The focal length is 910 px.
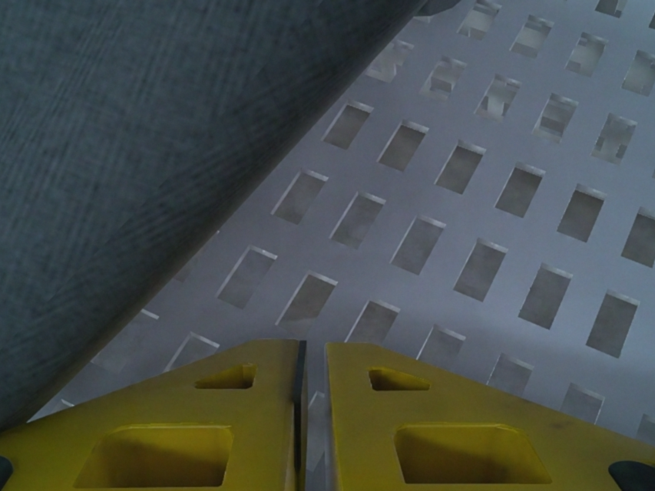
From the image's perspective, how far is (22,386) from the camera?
0.223ft

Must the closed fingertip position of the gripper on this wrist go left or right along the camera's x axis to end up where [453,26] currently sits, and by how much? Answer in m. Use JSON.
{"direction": "right", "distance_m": 0.023}

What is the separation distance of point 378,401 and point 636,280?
0.06 m

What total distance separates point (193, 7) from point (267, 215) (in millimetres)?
73

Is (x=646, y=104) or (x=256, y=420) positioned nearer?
(x=256, y=420)

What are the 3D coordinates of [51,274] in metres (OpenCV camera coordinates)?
(-0.019, 0.002, 0.064)

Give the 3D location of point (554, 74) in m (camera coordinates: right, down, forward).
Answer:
(0.037, -0.028, 0.149)

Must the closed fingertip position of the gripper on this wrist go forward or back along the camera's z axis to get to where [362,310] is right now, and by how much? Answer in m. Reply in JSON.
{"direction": "forward", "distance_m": 0.024}

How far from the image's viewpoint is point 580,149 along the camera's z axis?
0.14m

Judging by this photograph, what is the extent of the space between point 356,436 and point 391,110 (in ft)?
0.27

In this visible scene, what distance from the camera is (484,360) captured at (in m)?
0.12

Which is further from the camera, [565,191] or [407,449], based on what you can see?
[565,191]

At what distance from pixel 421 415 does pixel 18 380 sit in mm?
32

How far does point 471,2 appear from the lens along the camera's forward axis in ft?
0.52

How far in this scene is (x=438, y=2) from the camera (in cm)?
12.3

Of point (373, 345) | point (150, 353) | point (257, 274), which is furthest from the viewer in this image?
point (257, 274)

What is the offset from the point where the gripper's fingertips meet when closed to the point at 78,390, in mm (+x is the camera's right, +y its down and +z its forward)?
(-30, 4, 17)

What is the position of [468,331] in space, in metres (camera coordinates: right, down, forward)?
(0.019, 0.011, 0.121)

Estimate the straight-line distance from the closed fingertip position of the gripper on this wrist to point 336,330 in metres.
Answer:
0.02

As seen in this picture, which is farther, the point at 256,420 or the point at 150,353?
the point at 150,353

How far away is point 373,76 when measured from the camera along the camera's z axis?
0.26m

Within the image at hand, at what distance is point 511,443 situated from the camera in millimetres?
74

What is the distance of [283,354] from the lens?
0.09 m

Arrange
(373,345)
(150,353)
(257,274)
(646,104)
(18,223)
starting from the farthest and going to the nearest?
(257,274) → (646,104) → (150,353) → (373,345) → (18,223)

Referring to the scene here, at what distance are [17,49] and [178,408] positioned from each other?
1.23 inches

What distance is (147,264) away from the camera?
6.6 cm

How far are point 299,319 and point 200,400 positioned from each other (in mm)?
163
